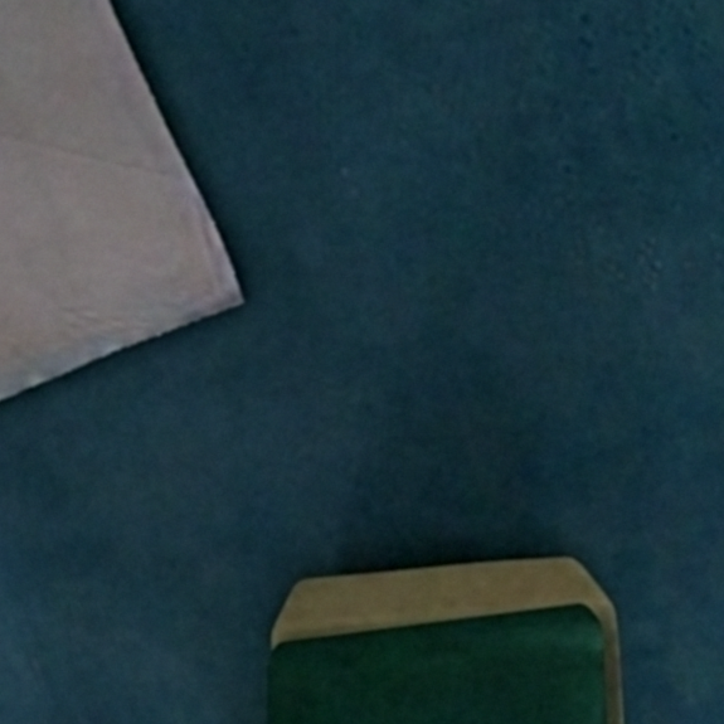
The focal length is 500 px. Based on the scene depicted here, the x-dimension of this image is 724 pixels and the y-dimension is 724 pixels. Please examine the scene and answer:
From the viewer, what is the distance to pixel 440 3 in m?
0.116

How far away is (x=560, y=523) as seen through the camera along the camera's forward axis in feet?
0.376

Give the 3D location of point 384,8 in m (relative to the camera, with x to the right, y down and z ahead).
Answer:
(0.006, -0.074, 0.116)

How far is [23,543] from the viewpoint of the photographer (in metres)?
0.121

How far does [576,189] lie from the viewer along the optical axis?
114mm

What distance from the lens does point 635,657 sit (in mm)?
114

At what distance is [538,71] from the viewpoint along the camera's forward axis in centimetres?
11.5

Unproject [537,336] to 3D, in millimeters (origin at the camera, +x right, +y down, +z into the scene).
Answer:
(42, -3, 115)

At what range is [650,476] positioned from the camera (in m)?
0.113

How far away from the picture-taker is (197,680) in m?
0.119

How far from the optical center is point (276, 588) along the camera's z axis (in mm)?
118

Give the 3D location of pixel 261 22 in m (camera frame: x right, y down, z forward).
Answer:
(-0.021, -0.071, 0.118)

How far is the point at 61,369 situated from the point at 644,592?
0.148m
